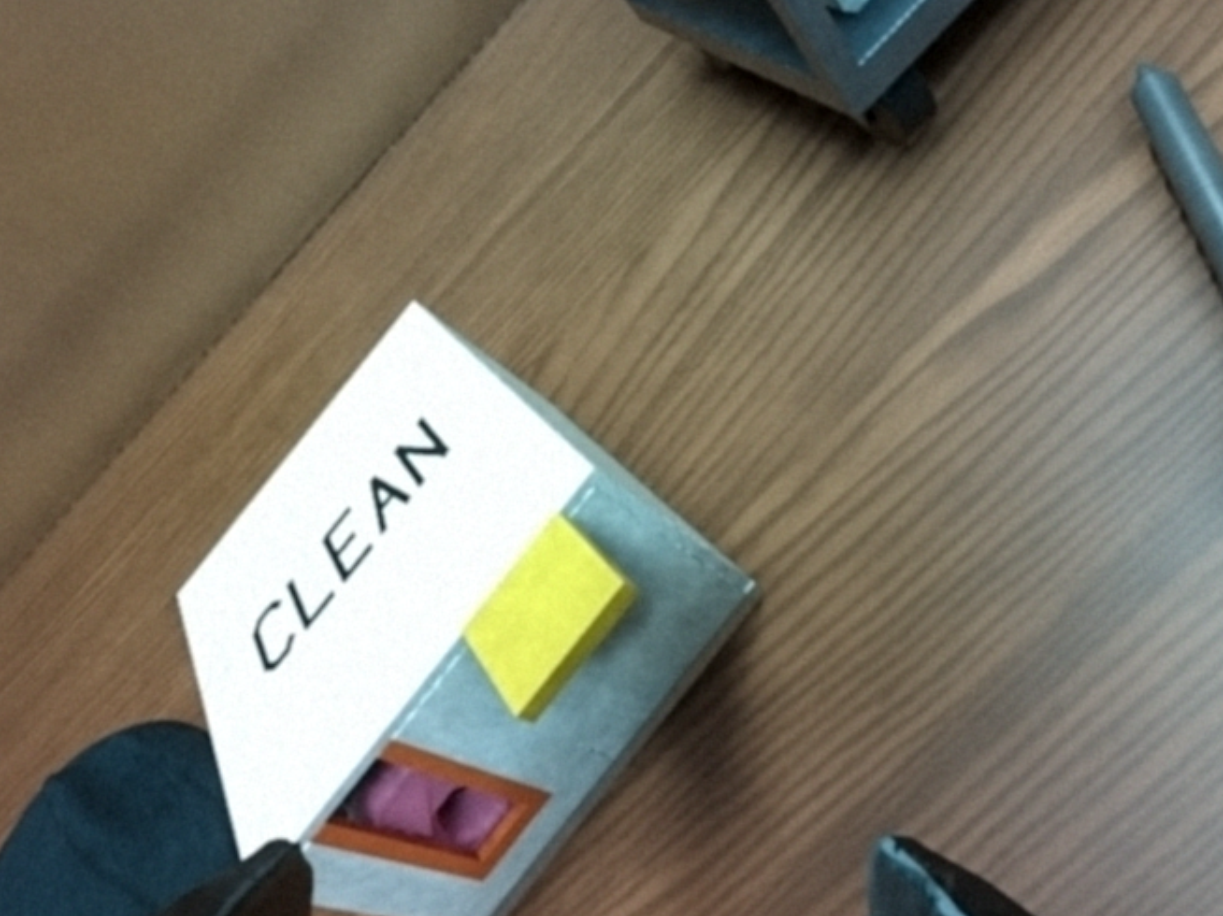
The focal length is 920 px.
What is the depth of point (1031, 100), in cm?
24.8
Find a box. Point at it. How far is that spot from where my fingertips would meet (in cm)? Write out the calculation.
Where the fingertips would meet: at (588, 890), depth: about 8.7 cm
Box: at (537, 640), depth: about 16.5 cm
Ahead = object depth - fingertip depth = 16.5 - 8.7 = 7.8 cm
Right of the fingertips: about -1.2 cm
Down from the fingertips: about -0.4 cm
Total distance = sqrt(ahead^2 + right^2 + down^2) = sqrt(7.8^2 + (-1.2)^2 + (-0.4)^2) = 7.9 cm
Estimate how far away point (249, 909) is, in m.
0.075
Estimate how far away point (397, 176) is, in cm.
49.5
